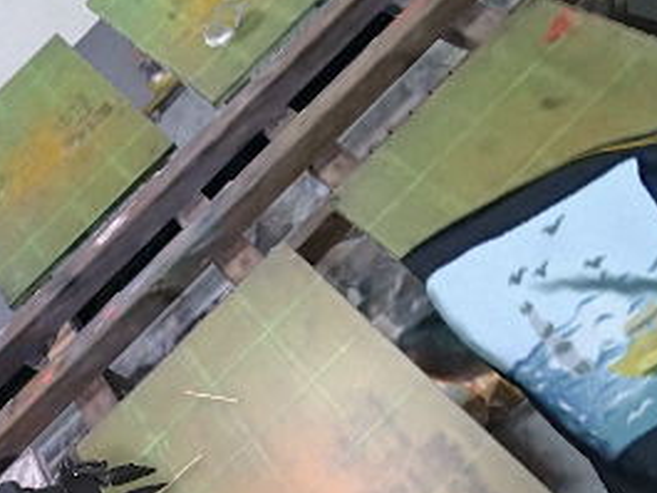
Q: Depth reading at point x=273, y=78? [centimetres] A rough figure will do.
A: About 118 centimeters.
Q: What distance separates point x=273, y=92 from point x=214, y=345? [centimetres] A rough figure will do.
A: The distance is about 41 centimeters.
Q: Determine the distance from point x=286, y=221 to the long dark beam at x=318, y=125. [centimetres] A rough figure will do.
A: I get 126 centimeters.
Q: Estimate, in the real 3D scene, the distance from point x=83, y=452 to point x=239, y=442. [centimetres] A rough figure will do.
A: The distance is about 25 centimeters.
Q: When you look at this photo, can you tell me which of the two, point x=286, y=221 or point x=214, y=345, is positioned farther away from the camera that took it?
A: The more distant is point x=286, y=221.
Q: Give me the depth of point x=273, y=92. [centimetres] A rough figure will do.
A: Point x=273, y=92 sits about 119 centimeters away.
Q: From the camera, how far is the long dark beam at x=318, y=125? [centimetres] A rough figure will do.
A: Somewhere near 110 centimeters.
